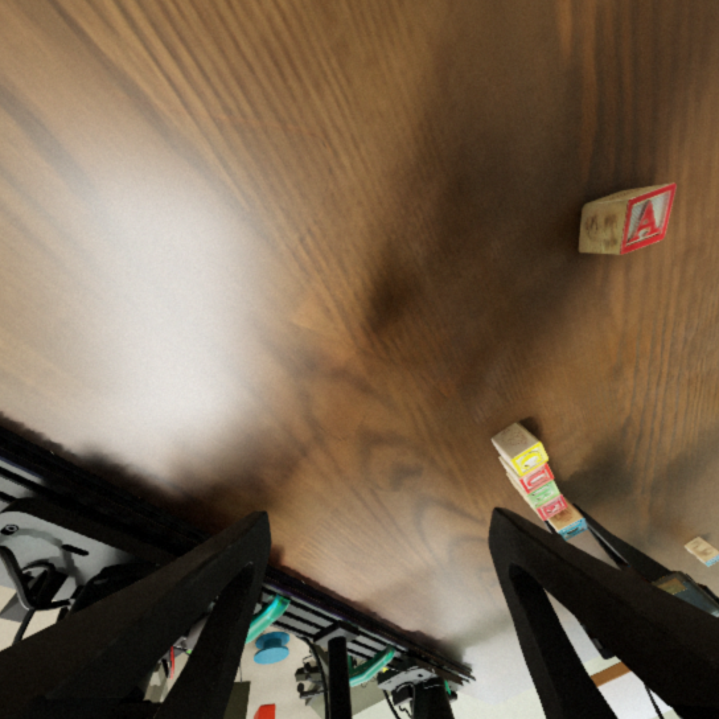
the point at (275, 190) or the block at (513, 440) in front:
point at (275, 190)
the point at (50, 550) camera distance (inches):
6.5
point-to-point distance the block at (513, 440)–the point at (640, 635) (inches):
9.0
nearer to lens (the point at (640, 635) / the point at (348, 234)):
point at (640, 635)
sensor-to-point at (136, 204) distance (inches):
5.8
